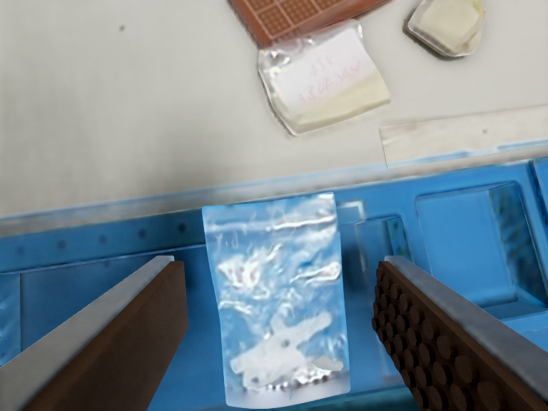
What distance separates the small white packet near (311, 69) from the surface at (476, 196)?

About 7.5 centimetres apart.

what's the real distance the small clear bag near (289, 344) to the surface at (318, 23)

Around 11.6 centimetres.

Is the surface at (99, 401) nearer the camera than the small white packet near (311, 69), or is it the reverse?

Going with the surface at (99, 401).

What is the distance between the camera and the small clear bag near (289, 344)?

I'd estimate 7.4 centimetres.

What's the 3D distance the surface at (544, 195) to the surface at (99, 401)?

Roughly 12.0 centimetres in a straight line.

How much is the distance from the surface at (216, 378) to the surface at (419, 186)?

~8.9 centimetres

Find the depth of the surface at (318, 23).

About 9.3 centimetres.

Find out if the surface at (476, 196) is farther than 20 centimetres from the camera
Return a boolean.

False

